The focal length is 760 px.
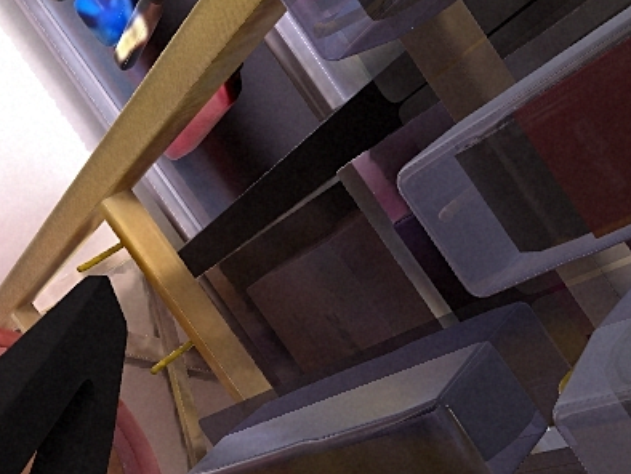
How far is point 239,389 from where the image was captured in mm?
527

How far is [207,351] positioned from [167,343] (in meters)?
0.413

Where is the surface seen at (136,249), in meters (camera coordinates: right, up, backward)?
(-0.119, -0.007, -0.523)

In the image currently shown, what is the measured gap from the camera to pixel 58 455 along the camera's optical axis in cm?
11.0

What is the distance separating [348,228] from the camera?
0.743 meters

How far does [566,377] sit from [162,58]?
0.251m

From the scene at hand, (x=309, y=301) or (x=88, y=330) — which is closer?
(x=88, y=330)

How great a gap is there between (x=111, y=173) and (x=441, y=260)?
24.2 centimetres

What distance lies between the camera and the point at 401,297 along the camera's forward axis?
0.748 m

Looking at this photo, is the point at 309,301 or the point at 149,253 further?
the point at 309,301

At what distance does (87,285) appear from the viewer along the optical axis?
11.2 cm

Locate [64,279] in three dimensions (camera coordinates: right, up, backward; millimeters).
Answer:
(-291, -48, -922)

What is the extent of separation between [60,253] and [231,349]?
0.590ft

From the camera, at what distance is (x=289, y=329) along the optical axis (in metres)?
0.883

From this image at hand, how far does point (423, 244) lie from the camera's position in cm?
56.9

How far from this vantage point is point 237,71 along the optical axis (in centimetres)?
74.6

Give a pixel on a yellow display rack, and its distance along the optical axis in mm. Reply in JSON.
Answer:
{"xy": [191, 63], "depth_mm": 378}
